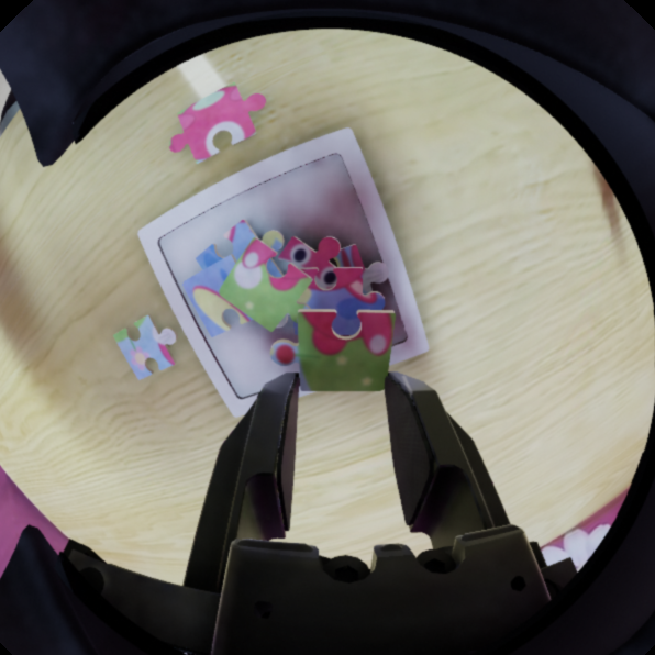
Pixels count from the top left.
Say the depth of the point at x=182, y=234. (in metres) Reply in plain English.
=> Looks like 0.128 m.
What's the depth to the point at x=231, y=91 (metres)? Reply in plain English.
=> 0.106 m.
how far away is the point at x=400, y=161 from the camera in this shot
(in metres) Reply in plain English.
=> 0.120 m or so.
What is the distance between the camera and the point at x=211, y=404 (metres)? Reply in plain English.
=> Looks like 0.162 m.
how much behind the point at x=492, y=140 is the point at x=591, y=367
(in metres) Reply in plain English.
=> Close to 0.042 m.
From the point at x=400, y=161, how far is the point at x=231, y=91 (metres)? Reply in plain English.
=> Roughly 0.083 m.
